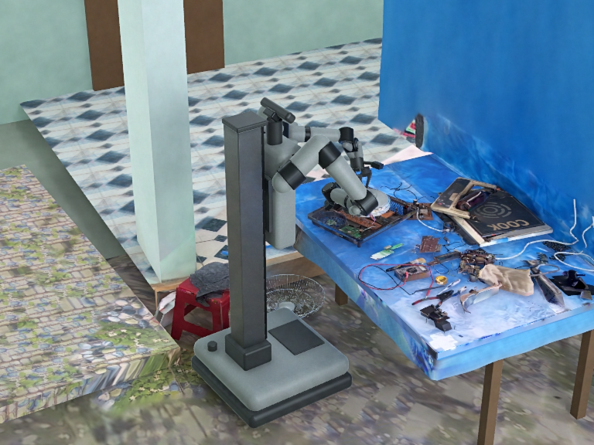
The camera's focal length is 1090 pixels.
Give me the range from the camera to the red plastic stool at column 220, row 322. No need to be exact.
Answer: Close to 4.6 m.
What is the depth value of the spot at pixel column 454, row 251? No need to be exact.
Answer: Roughly 4.2 m from the viewpoint.
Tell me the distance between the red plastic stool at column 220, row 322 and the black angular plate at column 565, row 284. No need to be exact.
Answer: The distance is about 1.5 m.
